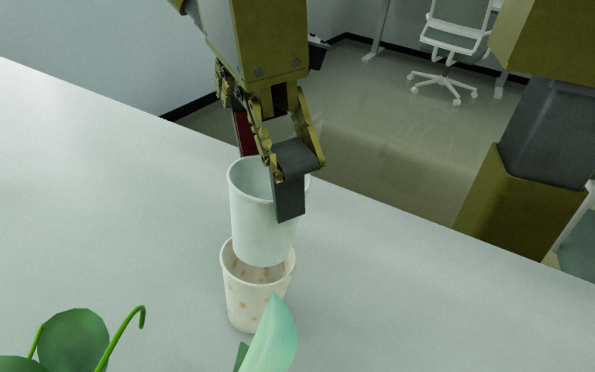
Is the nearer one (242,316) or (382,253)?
(242,316)

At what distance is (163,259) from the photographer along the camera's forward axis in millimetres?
474

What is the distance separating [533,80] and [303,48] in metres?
0.615

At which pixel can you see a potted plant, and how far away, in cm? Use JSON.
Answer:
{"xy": [70, 351], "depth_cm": 20.2}

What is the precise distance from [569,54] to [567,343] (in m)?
0.383

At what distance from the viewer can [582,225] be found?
1298mm

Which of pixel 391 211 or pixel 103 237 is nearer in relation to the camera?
pixel 103 237

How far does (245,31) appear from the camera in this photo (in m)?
0.199

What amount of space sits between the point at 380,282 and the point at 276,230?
22.9 cm

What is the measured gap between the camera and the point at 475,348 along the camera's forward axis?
0.430m

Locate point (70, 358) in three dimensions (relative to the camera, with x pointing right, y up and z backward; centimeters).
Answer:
(-11.8, -9.0, -20.1)

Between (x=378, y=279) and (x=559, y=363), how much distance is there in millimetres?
213

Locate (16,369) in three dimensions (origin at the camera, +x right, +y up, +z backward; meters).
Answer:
(-0.106, -0.069, -0.147)

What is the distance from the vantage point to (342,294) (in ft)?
1.534

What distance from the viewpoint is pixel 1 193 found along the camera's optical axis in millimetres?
531

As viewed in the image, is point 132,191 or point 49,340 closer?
point 49,340

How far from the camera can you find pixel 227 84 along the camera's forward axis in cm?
27.8

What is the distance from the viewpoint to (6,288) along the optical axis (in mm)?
411
